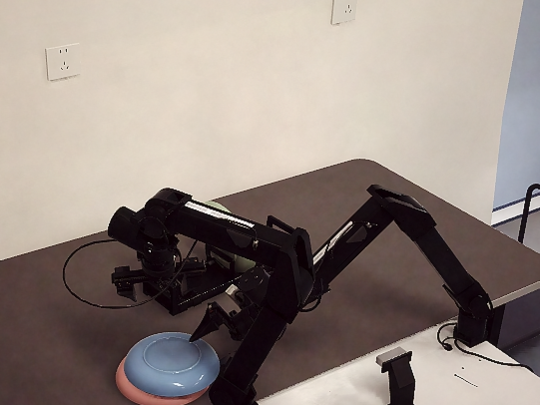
camera-to-blue plate @ (191, 362) distance (m) = 1.82
which farther the trolley @ (526, 309) or the pink plate @ (169, 402) = trolley
the spot at pixel (72, 353) camera distance (m) = 1.90
the trolley @ (526, 309) distance from the pink plate @ (169, 402) (m) = 1.83
range the blue plate @ (191, 362) to the spot at pixel (59, 255) (m) = 0.59
deeper of the spot at pixel (190, 163) and the spot at pixel (284, 267) = spot at pixel (190, 163)
